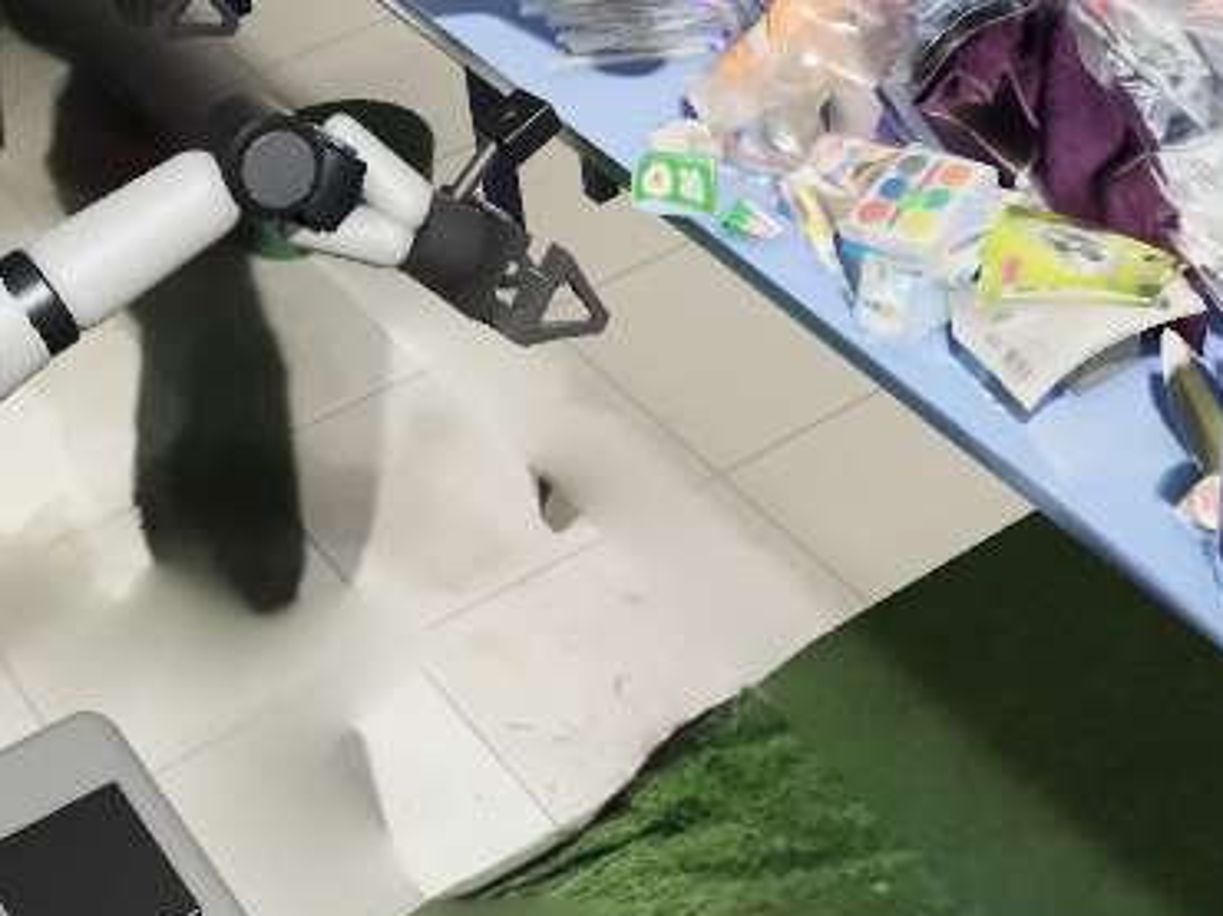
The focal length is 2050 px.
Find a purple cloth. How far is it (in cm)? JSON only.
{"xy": [1036, 133], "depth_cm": 145.7}
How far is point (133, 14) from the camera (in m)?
1.644
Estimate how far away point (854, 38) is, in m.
1.585
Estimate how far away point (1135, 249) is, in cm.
136.8
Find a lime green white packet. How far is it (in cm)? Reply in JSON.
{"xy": [1062, 279], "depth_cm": 135.7}
